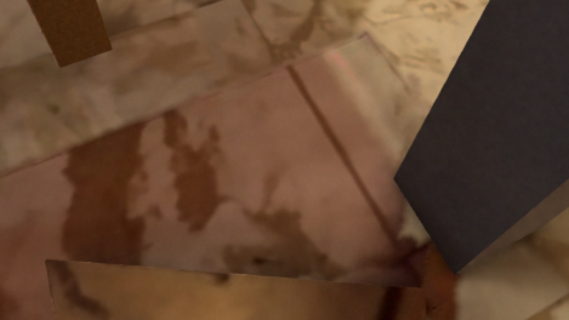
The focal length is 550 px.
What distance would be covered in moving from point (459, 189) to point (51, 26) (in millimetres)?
393

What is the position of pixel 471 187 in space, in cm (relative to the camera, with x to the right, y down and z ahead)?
(14.5, 2.1, 41.8)

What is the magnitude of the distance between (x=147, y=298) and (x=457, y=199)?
0.835 ft

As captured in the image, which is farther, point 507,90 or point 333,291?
point 333,291

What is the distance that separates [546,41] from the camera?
0.297m

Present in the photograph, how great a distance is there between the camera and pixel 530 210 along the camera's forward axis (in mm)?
361

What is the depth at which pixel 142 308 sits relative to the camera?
410mm

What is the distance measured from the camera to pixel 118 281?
1.372ft

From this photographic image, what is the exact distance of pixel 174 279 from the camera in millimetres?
421

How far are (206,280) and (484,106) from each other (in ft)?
0.784

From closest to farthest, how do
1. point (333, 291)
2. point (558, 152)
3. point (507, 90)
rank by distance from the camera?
point (558, 152), point (507, 90), point (333, 291)

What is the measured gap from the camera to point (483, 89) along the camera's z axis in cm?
36.2

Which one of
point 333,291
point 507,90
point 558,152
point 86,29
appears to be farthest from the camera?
point 86,29

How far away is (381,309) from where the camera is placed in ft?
1.374

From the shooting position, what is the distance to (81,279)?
0.418 meters

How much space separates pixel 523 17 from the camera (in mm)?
307

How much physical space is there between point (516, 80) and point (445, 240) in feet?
0.654

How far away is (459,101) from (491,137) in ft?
0.123

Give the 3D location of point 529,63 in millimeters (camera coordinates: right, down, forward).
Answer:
(143, -56, 315)

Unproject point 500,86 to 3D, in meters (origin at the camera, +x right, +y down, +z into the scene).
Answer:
(0.138, -0.047, 0.345)

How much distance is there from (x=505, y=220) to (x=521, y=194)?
0.112ft

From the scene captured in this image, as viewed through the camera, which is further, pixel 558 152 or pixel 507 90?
pixel 507 90

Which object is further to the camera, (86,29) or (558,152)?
(86,29)
